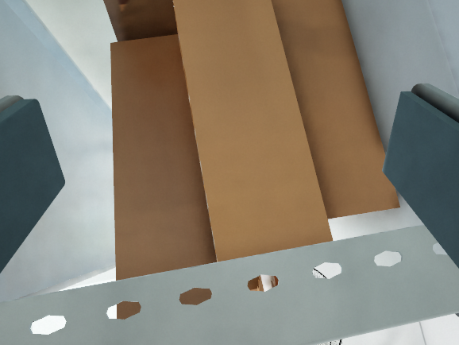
1. Determine the lateral and vertical displacement of the end effector required to align it with the brown cardboard box near (244, 160) in the gripper's own frame.
Right by 11 millimeters, then down by 62 millimeters.
2. What lateral and vertical jog brings the TCP onto the line toward the surface at (283, 206)?
Right by 32 millimeters, then down by 81 millimeters.
3. Is the pointing axis of your fingers within 30 millimeters of the surface at (226, 159)?
No.
4. Please tell me the depth of the surface at (226, 159) as seen from the camera.
186 millimeters.
5. The surface at (135, 206) is to the right of the end effector, true?
No.
6. Camera frame question: should the TCP go up or down to point at the surface at (135, 206)?
Down.
7. Is the gripper going to be short of the brown cardboard box near (244, 160) even after moving 190 millimeters in the direction it points?
No.
8. How far in front of the end effector tip, along its axis, is the surface at (135, 206)?
99 millimeters.
